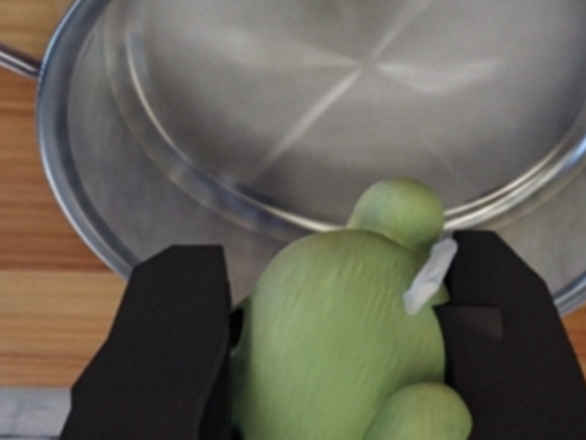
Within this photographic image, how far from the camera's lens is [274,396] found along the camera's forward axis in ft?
0.324

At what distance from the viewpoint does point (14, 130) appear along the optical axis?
182mm

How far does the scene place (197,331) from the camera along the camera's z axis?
0.339ft

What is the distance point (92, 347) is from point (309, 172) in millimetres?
83

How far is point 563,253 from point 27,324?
0.423 feet

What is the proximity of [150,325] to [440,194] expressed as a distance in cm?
9.3

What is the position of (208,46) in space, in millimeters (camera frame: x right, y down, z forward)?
(-14, -29, 162)

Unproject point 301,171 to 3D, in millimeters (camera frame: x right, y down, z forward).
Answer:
(2, -9, 182)

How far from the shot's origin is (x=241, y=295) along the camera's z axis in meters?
0.177

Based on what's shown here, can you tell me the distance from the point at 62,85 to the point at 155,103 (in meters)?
0.040

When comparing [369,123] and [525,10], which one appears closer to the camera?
[525,10]

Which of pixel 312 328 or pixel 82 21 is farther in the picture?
pixel 82 21

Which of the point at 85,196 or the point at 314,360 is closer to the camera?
the point at 314,360

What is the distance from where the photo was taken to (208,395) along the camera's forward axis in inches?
3.94

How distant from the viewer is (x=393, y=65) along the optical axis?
0.528 ft

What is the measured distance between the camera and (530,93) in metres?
0.164

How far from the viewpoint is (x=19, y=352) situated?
0.238 metres
